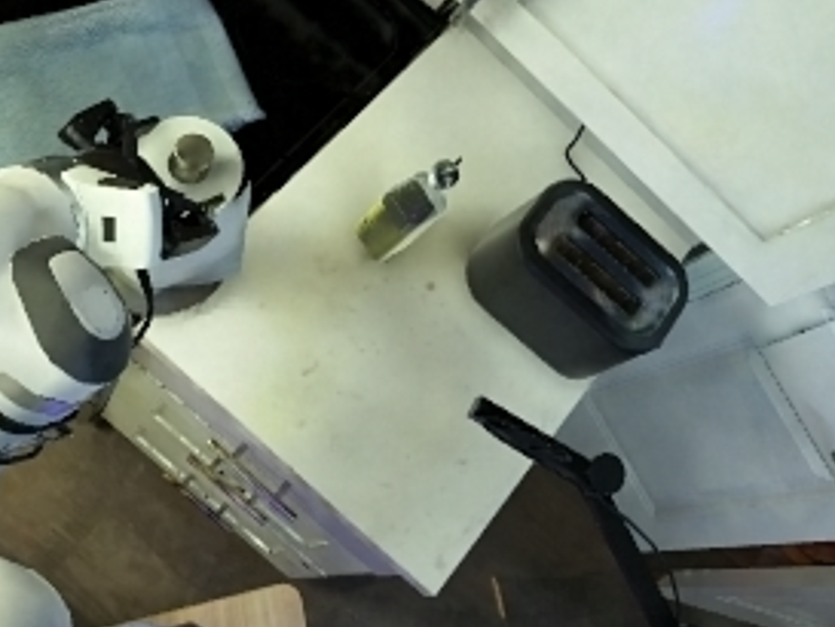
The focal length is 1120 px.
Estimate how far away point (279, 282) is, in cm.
139.2
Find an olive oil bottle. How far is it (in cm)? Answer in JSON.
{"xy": [393, 233], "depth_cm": 135.7}
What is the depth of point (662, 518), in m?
2.23
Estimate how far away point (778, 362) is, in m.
1.72
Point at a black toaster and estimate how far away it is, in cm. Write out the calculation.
Pixel: (613, 270)
Edges: (505, 217), (654, 348)
Span in the image = √((654 − 505)² + (348 − 217)²) = 198 px
Actual span ≈ 25.5 cm
Distance from the camera = focal length × actual span / span in the image = 1120 × 25.5 / 198 = 144.2 cm
